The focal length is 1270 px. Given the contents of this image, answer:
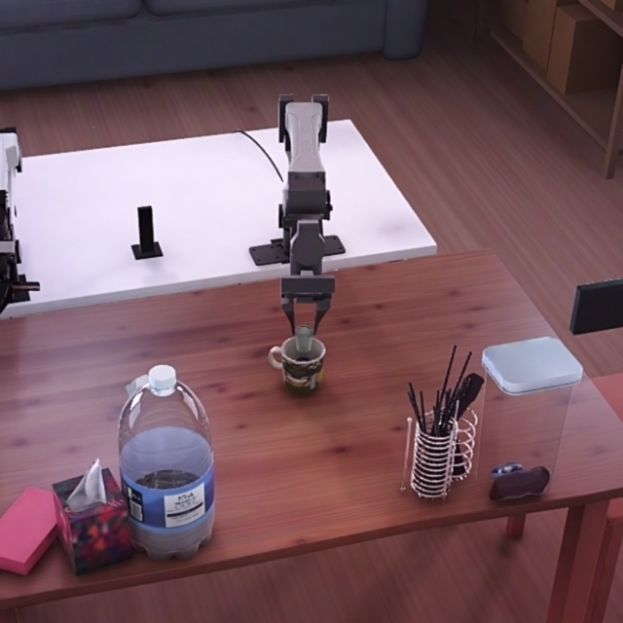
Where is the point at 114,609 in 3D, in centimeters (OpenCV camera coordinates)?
(-44.6, 67.4, 286.5)

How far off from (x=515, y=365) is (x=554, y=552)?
1206 millimetres

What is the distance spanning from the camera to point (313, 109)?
90.56 inches

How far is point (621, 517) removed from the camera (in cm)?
252.6

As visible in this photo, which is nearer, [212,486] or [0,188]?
[212,486]

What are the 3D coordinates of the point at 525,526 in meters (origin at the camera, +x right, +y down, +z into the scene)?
(0.525, 0.527, 3.112)

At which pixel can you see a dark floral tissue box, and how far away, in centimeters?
[101, 533], 193.8 centimeters

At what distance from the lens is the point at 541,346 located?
201.7 cm

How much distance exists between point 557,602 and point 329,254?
2.769ft

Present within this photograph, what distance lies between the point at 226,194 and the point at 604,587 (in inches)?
46.92

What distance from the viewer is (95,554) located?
195.6cm

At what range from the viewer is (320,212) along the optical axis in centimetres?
219.0

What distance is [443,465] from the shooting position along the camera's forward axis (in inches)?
82.07

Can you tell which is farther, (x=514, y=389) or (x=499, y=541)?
(x=499, y=541)

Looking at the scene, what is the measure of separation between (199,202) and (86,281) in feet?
1.255

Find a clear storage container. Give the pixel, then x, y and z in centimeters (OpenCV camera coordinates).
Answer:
(523,435), at (33.7, 19.7, 201.6)

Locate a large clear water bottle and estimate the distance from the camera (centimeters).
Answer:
[179, 520], 194.0 centimeters

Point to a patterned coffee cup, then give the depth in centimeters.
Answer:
(311,377), 231.3 centimeters

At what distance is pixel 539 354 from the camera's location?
199.8 cm

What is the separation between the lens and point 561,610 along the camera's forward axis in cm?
244.9

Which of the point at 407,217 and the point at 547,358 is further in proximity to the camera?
the point at 407,217
